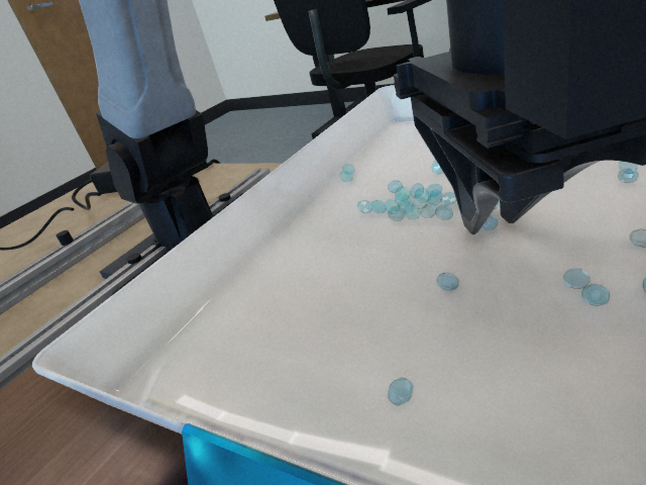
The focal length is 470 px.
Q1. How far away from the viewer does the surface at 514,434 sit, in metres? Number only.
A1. 0.157

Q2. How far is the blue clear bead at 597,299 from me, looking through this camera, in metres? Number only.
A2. 0.191

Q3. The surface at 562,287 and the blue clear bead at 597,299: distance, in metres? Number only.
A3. 0.021

